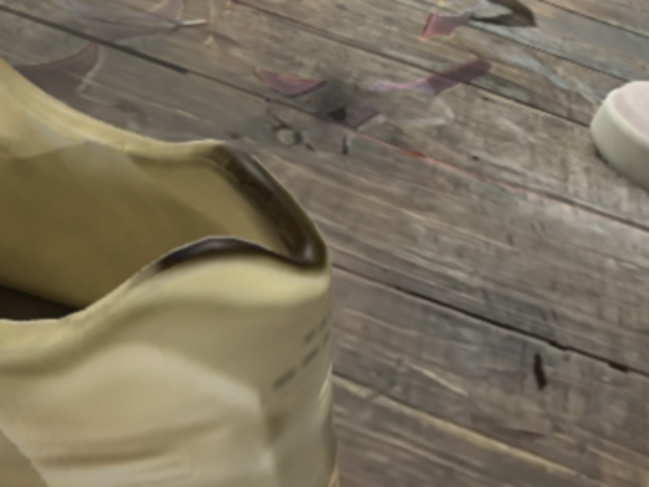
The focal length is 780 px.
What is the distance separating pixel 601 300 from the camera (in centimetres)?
34.3

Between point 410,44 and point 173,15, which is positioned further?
point 410,44

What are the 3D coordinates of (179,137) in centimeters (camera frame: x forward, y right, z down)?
(36.4, -6.7, -4.9)

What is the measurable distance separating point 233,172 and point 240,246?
2.2 centimetres

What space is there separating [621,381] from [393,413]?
0.101 meters

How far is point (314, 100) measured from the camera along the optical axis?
419mm

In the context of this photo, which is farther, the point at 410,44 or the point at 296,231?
the point at 410,44

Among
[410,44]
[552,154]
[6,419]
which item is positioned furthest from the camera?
[410,44]

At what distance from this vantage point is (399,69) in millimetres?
471

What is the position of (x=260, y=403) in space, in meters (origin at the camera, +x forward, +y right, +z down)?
(0.147, -0.012, 0.029)

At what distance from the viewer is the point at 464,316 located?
0.315m

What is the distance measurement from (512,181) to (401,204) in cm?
7.5

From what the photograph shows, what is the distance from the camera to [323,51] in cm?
46.5

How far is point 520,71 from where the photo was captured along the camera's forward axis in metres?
0.511

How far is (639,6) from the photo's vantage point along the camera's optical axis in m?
0.681

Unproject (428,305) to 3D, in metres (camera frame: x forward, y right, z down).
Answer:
(0.315, 0.042, 0.025)

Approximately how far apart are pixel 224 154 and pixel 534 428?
179 mm

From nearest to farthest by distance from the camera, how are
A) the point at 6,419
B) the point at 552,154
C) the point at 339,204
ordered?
1. the point at 6,419
2. the point at 339,204
3. the point at 552,154

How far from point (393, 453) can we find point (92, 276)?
0.364ft

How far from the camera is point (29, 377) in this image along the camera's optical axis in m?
0.137

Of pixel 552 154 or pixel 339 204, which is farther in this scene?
pixel 552 154

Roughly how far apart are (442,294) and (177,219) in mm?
152

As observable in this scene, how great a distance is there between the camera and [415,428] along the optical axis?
268 millimetres
